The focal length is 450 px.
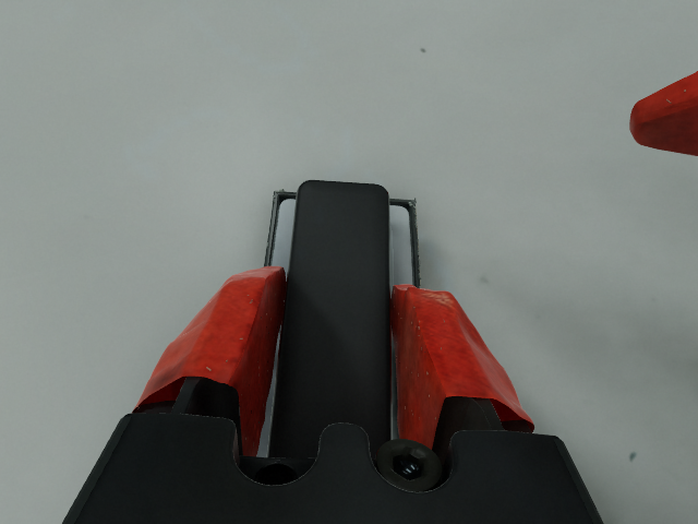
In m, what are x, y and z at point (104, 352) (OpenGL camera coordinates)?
(-0.075, -0.028, -0.139)

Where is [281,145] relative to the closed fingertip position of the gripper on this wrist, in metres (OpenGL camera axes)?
(-0.025, 0.053, -0.070)

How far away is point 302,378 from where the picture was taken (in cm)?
10.0

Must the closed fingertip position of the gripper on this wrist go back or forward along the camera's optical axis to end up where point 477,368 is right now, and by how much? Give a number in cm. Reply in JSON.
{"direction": "back", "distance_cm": 4.5}

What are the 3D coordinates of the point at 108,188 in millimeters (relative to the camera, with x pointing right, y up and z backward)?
(-89, 27, -167)

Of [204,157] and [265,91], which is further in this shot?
[265,91]

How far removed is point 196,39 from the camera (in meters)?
0.21

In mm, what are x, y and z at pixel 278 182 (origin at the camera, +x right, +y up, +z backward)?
(-27, 31, -175)

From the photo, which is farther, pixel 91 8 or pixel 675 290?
pixel 91 8

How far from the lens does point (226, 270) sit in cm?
15.5

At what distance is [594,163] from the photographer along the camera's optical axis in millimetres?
194

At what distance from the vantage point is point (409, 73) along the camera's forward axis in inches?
8.33

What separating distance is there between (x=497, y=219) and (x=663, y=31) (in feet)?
0.56

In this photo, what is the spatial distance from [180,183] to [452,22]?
6.42 inches

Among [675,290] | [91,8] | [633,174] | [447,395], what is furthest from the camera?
[91,8]

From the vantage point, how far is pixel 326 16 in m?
0.23

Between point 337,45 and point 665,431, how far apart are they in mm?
204

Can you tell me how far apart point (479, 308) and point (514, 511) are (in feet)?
0.43

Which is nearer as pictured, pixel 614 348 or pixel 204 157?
pixel 614 348

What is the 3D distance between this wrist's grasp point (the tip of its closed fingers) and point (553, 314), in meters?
0.09

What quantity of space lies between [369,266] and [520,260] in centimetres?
7.9

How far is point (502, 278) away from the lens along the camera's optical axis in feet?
0.53

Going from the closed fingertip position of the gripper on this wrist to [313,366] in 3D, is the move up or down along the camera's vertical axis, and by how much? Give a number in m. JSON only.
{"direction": "down", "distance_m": 0.018}

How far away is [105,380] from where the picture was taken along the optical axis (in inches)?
5.31

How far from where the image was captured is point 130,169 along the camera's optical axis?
0.17m

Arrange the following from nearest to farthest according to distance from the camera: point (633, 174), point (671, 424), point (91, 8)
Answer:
point (671, 424) < point (633, 174) < point (91, 8)

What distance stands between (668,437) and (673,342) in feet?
0.11
